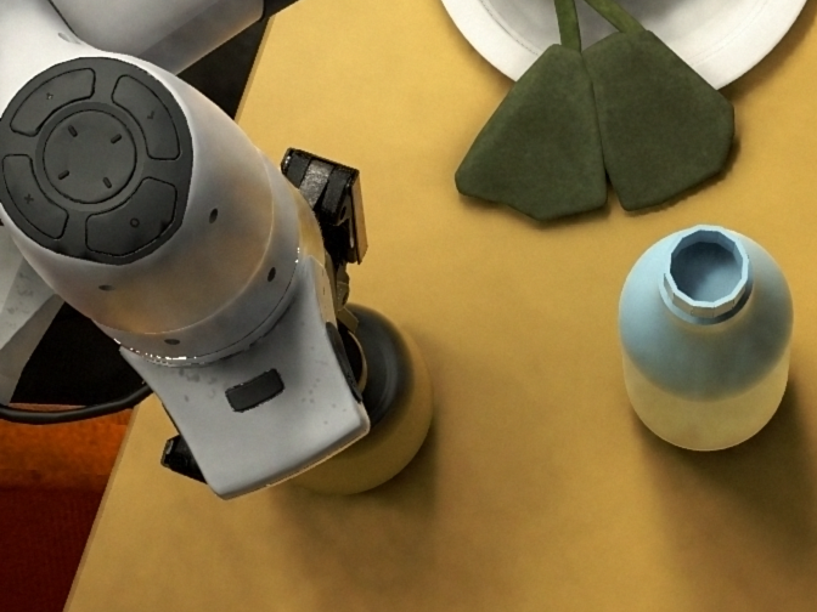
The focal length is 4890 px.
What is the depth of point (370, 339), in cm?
202.0
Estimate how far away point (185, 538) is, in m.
2.072
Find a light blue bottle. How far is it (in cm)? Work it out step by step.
Position in the image: (709, 396)
Edge pixels: (620, 337), (791, 337)
Span in the image = 791 - 620 = 171 px
Real span ~ 6.8 cm
Depth = focal length * real span / span in the image = 4890 * 6.8 / 171 = 194.5 cm
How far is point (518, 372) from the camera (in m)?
2.086
